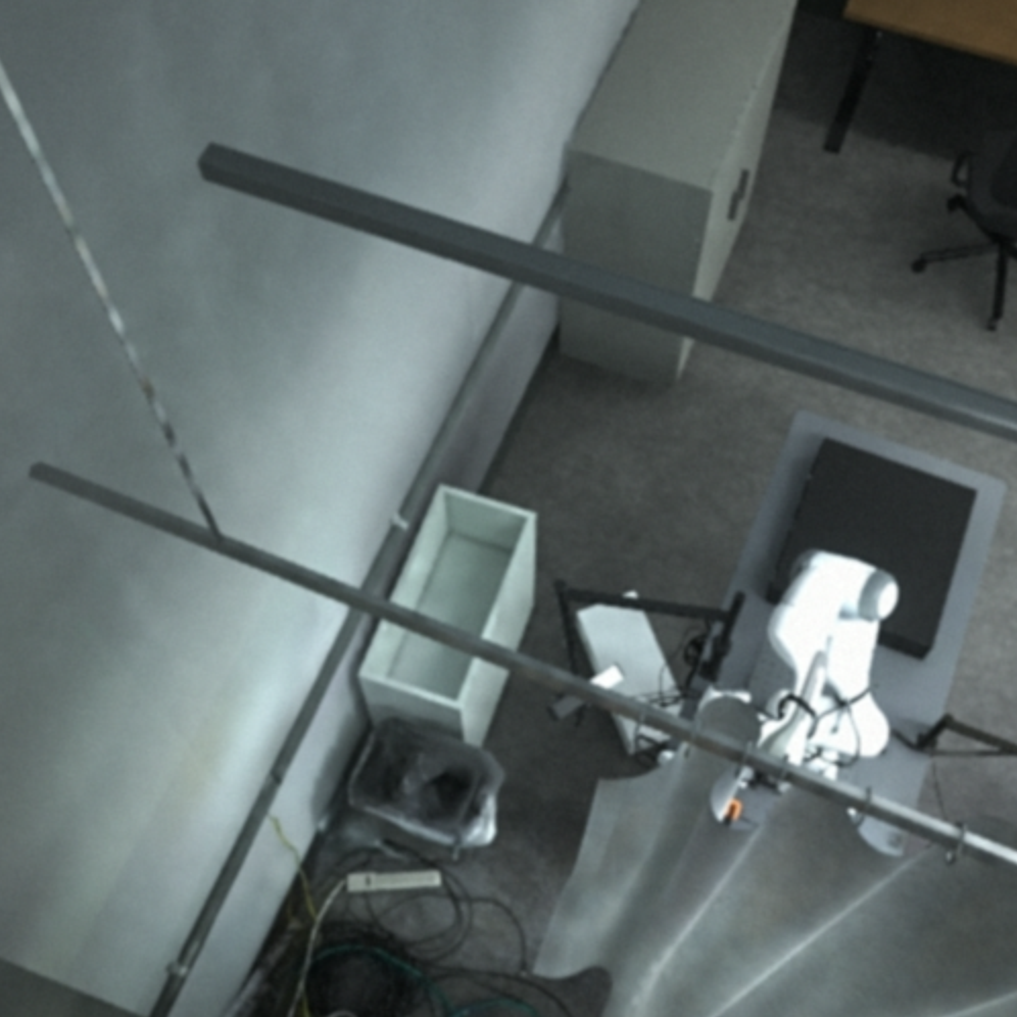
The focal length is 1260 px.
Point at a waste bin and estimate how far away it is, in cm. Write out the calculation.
Location: (397, 781)
Endpoints: (357, 765), (493, 816)
Apparent size = sqrt((493 - 357)**2 + (816 - 765)**2) = 145 px
True size ~ 39.6 cm
Distance from the camera = focal length * true size / apparent size = 1260 * 39.6 / 145 = 344.1 cm
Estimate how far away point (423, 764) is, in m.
3.57
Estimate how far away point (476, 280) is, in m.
3.36
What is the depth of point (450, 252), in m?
1.72
